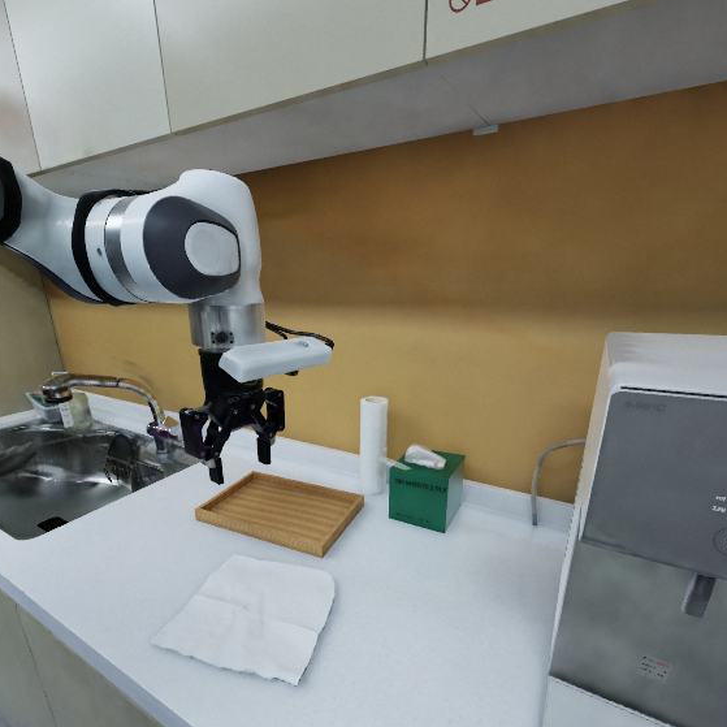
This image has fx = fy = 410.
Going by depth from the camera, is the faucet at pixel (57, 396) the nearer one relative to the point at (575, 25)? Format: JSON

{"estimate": false}

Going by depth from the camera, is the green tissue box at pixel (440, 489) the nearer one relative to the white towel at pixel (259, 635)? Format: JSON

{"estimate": false}

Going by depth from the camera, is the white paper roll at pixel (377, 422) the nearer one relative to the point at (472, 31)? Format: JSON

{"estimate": false}

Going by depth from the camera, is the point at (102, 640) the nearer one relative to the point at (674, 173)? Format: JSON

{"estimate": true}

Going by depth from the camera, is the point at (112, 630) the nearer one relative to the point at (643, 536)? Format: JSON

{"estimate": false}

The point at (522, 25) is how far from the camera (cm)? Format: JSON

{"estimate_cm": 43.1}

